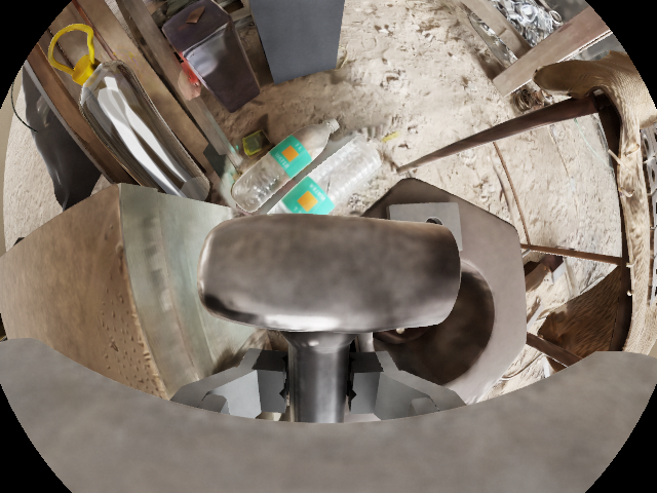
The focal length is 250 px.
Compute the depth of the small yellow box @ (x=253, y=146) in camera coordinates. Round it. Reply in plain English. Looking through the camera, the small yellow box @ (x=253, y=146) is about 17in away.
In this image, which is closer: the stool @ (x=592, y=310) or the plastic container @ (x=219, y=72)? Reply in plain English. Between the plastic container @ (x=219, y=72) and the stool @ (x=592, y=310), the nearer to the camera turns out to be the stool.
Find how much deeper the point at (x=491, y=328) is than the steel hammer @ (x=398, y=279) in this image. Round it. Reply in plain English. The camera's distance to the point at (x=491, y=328) is greater than its distance to the steel hammer @ (x=398, y=279) by 2in.
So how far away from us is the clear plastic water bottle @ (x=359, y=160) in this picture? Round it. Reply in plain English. The clear plastic water bottle @ (x=359, y=160) appears at a camera distance of 16in.
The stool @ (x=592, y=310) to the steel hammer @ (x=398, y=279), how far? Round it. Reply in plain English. The distance separating the stool @ (x=592, y=310) and the steel hammer @ (x=398, y=279) is roughly 15in.
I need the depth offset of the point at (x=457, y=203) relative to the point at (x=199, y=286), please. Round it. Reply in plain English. Depth-wise, the point at (x=457, y=203) exceeds the point at (x=199, y=286) by 2in.
